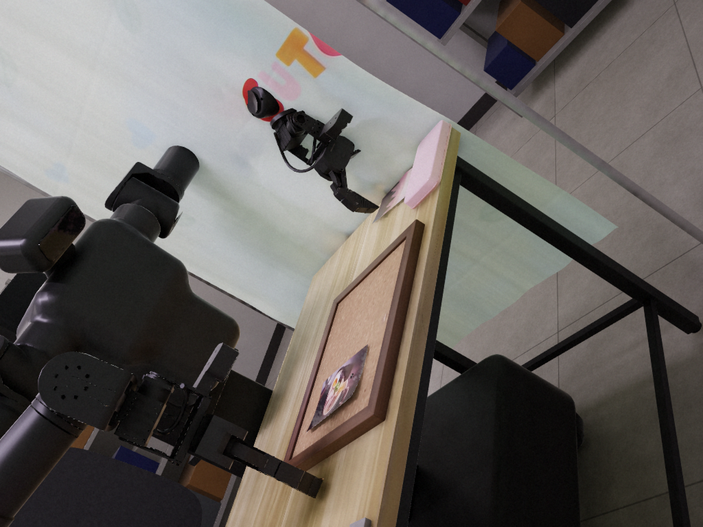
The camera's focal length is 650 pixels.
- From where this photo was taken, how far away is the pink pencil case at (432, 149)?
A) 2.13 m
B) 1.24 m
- B) 1.24 m
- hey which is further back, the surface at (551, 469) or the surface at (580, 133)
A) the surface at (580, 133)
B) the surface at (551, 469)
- A) the surface at (580, 133)
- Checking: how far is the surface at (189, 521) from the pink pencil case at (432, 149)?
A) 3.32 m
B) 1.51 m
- B) 1.51 m
